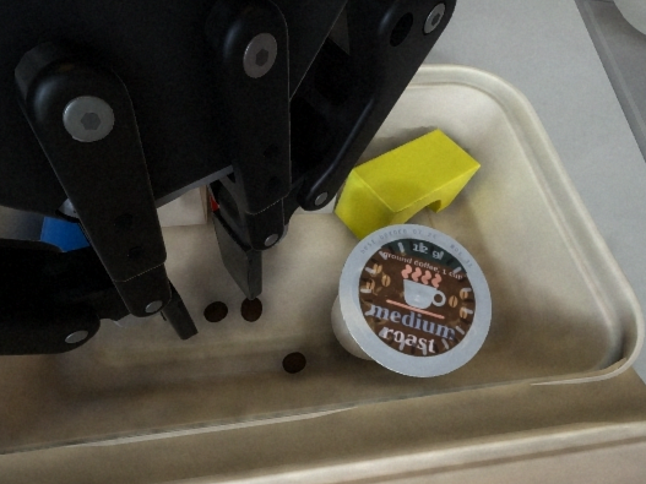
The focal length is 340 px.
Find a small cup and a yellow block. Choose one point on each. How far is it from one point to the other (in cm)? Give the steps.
Small cup: pixel (434, 322), depth: about 10.9 cm
Yellow block: pixel (433, 175), depth: about 15.7 cm
Offset in the image plane: about 6.6 cm
Depth offset = 15.7 - 10.9 = 4.8 cm
Distance = sqrt(offset in the image plane^2 + depth offset^2) = sqrt(6.6^2 + 4.8^2) = 8.2 cm
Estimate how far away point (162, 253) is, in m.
0.071
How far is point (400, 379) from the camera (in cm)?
12.7
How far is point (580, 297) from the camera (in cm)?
13.4
